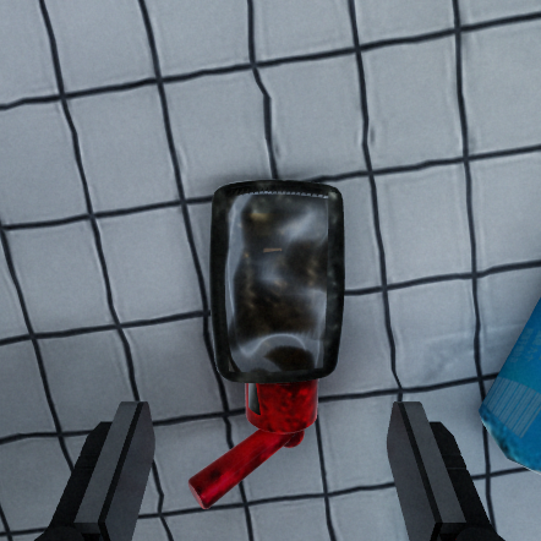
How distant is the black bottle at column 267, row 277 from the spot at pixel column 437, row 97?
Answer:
0.097 metres
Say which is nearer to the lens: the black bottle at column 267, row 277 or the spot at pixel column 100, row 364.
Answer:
the black bottle at column 267, row 277
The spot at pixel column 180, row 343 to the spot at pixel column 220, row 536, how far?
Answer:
0.099 metres
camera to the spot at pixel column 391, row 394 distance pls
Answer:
0.206 metres
